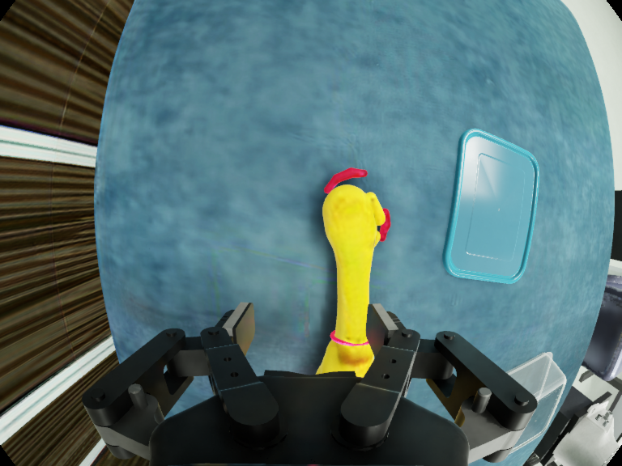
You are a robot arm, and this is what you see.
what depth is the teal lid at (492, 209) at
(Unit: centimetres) 20.4 centimeters
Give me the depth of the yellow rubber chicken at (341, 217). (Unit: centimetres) 18.0 centimeters
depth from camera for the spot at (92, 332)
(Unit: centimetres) 46.8 centimeters
